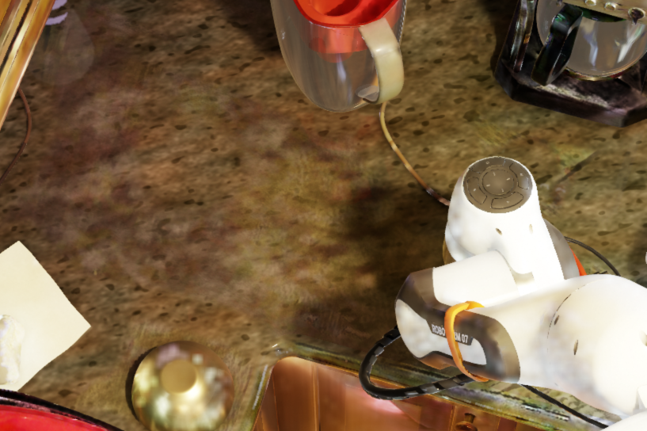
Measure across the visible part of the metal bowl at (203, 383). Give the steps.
Actual size ≈ 12.0 cm
Edges: (131, 390), (234, 390)
Size in pixels = 234 - 131 = 103 px
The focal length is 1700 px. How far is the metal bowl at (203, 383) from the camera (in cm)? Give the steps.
Depth = focal length * actual size / size in pixels = 1700 * 12.0 / 103 = 198.1 cm
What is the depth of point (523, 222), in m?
1.665
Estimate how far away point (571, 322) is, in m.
1.408
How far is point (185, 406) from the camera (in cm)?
194.6
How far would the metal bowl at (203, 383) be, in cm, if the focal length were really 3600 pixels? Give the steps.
Depth = focal length * actual size / size in pixels = 3600 * 12.0 / 103 = 419.4 cm
